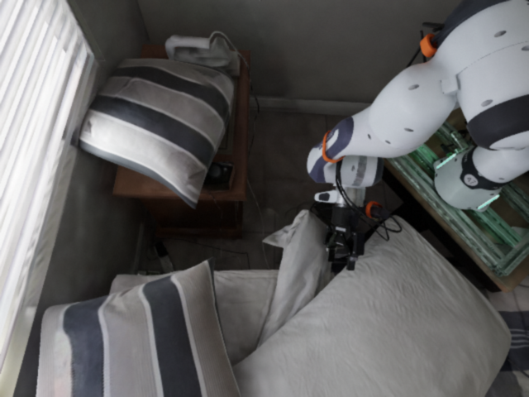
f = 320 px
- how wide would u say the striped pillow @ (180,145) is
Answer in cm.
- 40.4 cm
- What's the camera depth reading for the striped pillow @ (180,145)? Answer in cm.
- 87.7 cm
